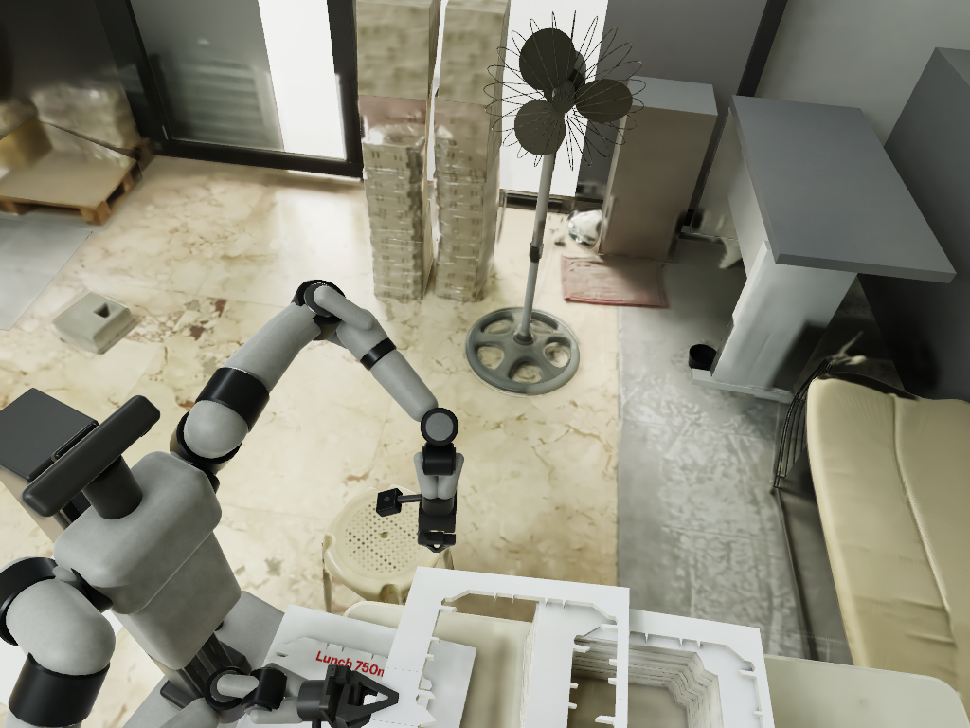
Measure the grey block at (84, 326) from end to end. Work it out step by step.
Real size ≈ 23.6 cm
Edges: (67, 342), (112, 301)
Size in pixels = sqrt((112 - 67)^2 + (342 - 301)^2) = 61 px
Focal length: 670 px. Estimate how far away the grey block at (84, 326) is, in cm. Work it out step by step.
Depth = focal length * real size / size in pixels = 670 * 23.6 / 61 = 259.2 cm
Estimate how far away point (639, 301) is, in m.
3.01
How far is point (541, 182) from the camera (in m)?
2.18
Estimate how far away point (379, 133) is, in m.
2.41
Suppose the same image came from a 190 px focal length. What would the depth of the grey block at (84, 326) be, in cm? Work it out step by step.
Depth = focal length * real size / size in pixels = 190 * 23.6 / 61 = 73.5 cm
